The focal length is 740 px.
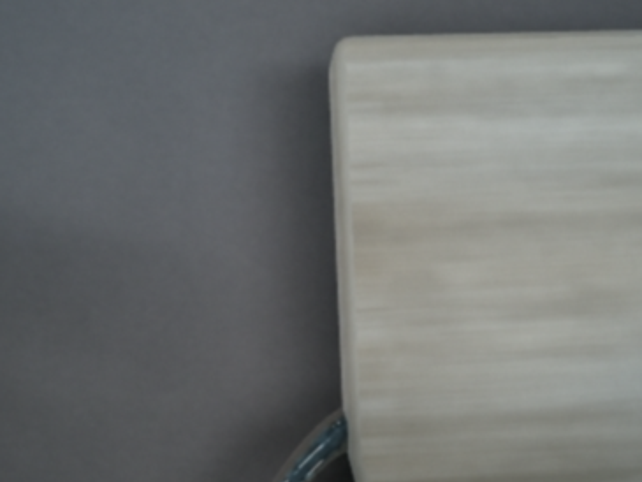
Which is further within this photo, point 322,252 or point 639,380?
point 322,252

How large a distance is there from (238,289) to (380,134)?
49 millimetres

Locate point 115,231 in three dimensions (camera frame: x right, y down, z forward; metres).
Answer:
(-0.044, -0.002, 0.160)

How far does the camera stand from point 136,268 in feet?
0.52

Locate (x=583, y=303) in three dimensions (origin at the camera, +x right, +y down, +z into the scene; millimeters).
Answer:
(49, 12, 136)

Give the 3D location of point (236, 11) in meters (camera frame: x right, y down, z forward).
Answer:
(-0.018, -0.050, 0.161)

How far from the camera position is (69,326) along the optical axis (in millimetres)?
159

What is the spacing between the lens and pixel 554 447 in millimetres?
135

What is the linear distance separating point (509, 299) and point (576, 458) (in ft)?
0.10

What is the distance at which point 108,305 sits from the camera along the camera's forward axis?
159mm

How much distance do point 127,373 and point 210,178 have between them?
46 mm

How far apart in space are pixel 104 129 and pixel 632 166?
0.11 m

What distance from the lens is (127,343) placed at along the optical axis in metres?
0.16

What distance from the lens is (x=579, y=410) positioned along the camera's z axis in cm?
13.6

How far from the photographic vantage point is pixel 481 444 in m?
0.14

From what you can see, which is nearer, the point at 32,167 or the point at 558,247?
the point at 558,247

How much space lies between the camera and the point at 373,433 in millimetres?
134

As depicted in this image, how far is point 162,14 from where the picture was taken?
161 mm

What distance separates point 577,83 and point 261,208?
0.07 meters

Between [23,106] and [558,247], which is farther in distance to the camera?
[23,106]

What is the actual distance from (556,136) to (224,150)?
0.07 metres
